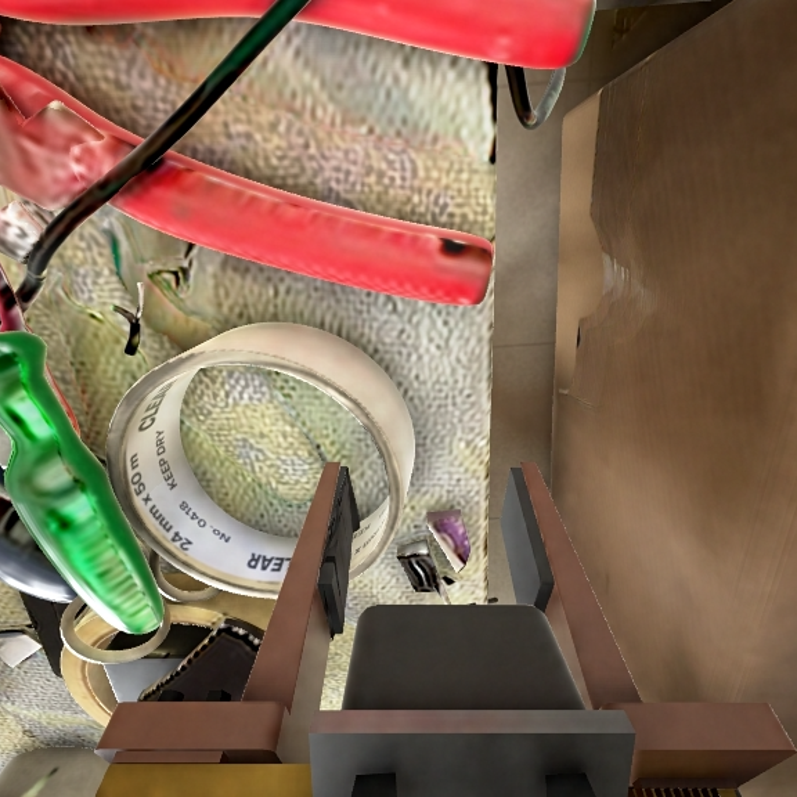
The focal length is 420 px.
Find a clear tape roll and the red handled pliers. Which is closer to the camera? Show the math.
Clear tape roll: pixel (163, 489), depth ≈ 14.2 cm
Red handled pliers: pixel (249, 224), depth ≈ 9.6 cm
Comparison: 9.6 < 14.2
Answer: red handled pliers
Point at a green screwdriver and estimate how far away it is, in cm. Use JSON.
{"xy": [13, 367], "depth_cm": 10.3}
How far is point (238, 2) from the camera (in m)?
0.085
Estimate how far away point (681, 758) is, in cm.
6.5
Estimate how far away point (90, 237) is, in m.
0.121
